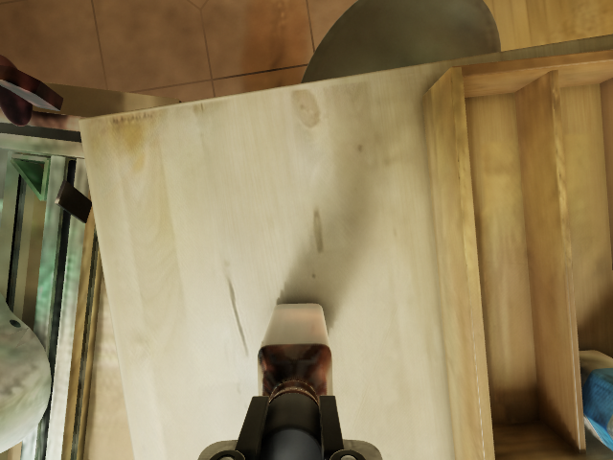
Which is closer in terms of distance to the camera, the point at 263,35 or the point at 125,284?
the point at 125,284

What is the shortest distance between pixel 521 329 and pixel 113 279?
32.2cm

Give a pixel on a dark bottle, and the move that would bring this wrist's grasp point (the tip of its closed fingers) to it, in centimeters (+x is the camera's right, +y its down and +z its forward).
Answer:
(303, 371), offset (0.4, -1.2, 1.8)

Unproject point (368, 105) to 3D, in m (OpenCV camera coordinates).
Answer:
(0.048, -0.097, 0.262)

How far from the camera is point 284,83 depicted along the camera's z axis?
1.167 meters

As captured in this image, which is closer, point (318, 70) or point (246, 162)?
point (246, 162)

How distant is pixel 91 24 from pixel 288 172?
1332mm

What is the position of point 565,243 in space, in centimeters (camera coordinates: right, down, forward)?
(16.9, 0.9, 21.9)

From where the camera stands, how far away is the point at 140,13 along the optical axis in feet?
3.805

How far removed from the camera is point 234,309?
26.9 centimetres

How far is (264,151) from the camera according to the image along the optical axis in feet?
0.866

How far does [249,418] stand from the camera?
0.127 meters

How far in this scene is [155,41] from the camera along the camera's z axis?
116.3 centimetres

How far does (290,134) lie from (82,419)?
1.206ft

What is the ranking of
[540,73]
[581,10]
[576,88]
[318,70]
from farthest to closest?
[581,10]
[318,70]
[576,88]
[540,73]

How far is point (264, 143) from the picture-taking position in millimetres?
264

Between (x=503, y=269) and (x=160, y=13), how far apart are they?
1.356 meters

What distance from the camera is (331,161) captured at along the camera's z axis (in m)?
0.264
